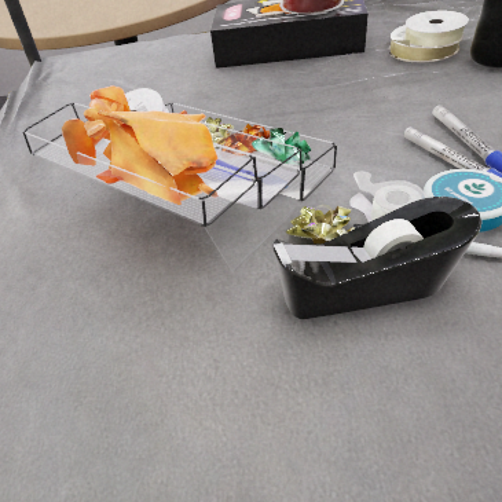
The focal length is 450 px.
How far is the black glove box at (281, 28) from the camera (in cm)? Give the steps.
True size ≈ 23.8 cm
Endpoints: (211, 37), (366, 19)
Apparent size = √((366 - 211)² + (37 - 19)²) = 156 px
Depth = focal length · true size / apparent size = 450 · 23.8 / 156 = 68.7 cm
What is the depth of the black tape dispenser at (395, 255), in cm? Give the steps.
True size ≈ 15.0 cm
Endpoints: (282, 287), (478, 232)
Apparent size = √((478 - 282)² + (287 - 232)²) = 204 px
Depth = focal length · true size / apparent size = 450 · 15.0 / 204 = 33.1 cm
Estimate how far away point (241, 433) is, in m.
0.328
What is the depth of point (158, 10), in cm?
104.7
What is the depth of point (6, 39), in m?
1.090
